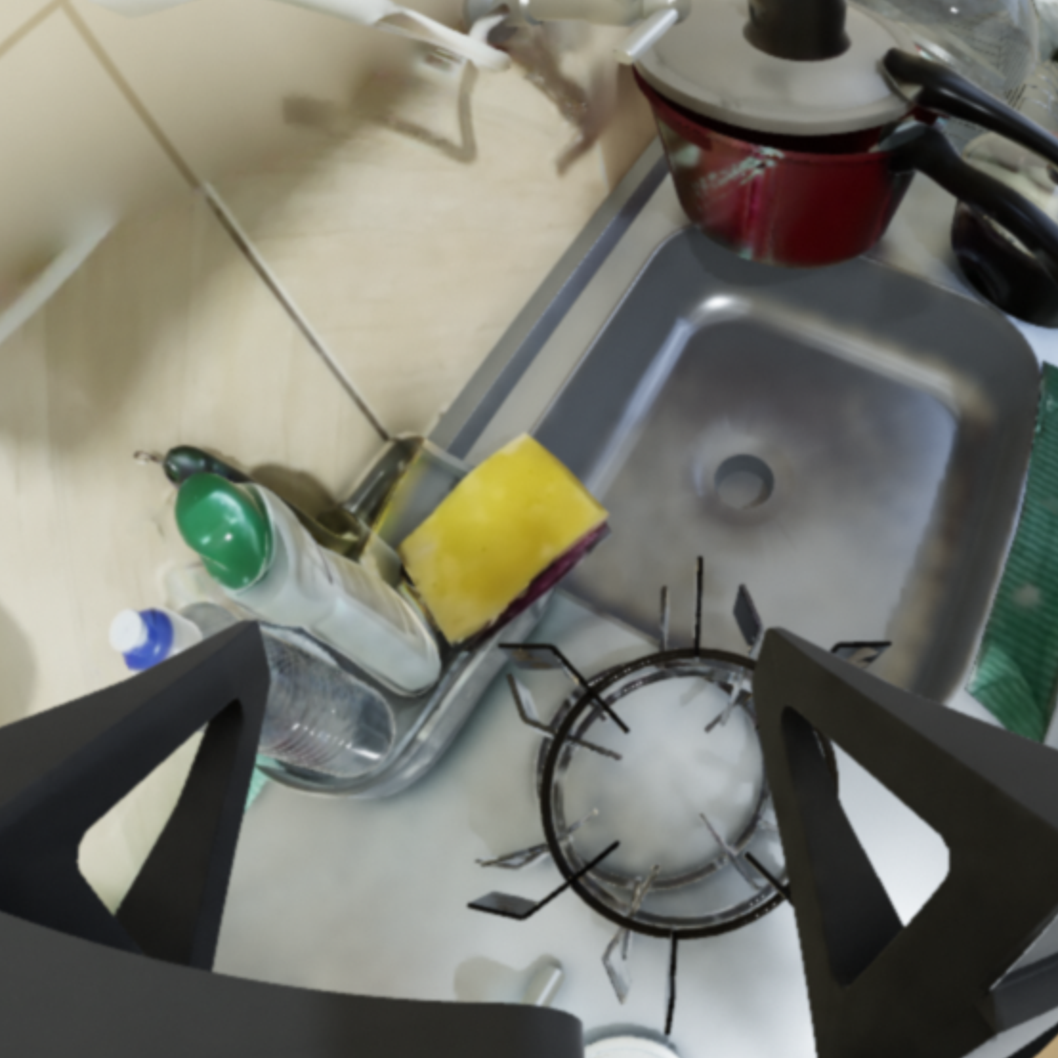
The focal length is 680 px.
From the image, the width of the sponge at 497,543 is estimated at 120 mm.
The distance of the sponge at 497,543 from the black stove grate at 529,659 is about 90 mm.
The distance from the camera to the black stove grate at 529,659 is 337 mm.
